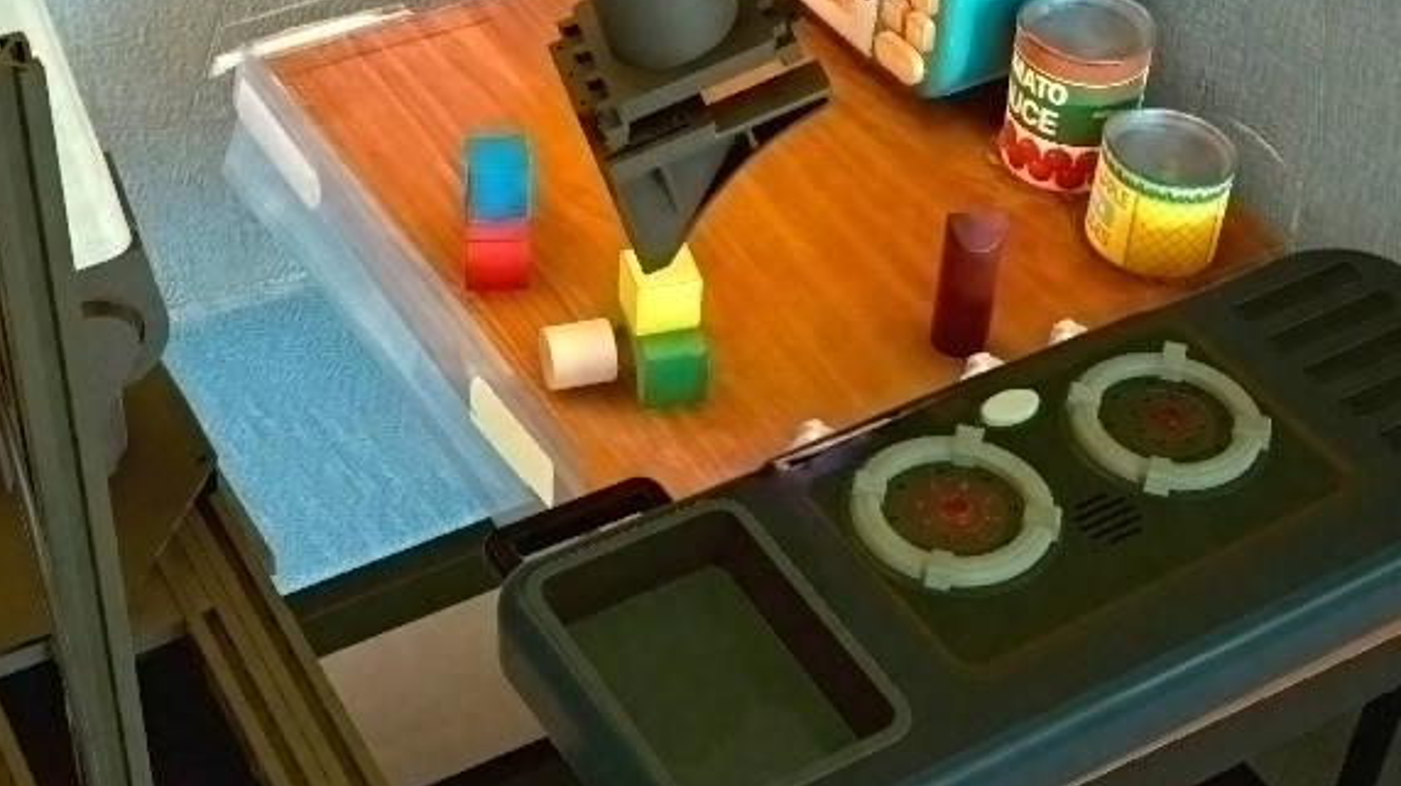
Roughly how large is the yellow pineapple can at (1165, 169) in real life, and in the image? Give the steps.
Actual size ≈ 8.4 cm
Edge pixels: (1144, 276), (1177, 110)
Size in the image = √((1177 − 1144)² + (276 − 110)²) = 169 px
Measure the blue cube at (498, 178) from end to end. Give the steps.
Actual size ≈ 4.1 cm
Edge pixels: (498, 134), (498, 220)
Size in the image = 220 − 134 = 86 px
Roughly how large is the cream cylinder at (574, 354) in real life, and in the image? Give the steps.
Actual size ≈ 3.5 cm
Edge pixels: (541, 360), (616, 347)
Size in the image = √((616 − 541)² + (360 − 347)²) = 76 px
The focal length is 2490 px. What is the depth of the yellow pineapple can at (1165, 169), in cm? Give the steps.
Depth = focal length × actual size / size in the image = 2490 × 8.4 / 169 = 123.8 cm
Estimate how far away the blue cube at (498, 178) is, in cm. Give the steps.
Depth = focal length × actual size / size in the image = 2490 × 4.1 / 86 = 118.7 cm
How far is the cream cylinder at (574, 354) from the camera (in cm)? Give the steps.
Depth = focal length × actual size / size in the image = 2490 × 3.5 / 76 = 114.7 cm
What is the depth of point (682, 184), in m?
1.044
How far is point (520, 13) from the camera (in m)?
1.367
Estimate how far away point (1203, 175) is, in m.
1.199
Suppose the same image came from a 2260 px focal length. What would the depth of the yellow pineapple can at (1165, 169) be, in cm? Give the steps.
Depth = focal length × actual size / size in the image = 2260 × 8.4 / 169 = 112.3 cm
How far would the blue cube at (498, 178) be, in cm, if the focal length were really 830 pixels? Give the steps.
Depth = focal length × actual size / size in the image = 830 × 4.1 / 86 = 39.6 cm
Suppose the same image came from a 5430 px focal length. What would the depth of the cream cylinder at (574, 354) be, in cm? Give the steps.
Depth = focal length × actual size / size in the image = 5430 × 3.5 / 76 = 250.1 cm
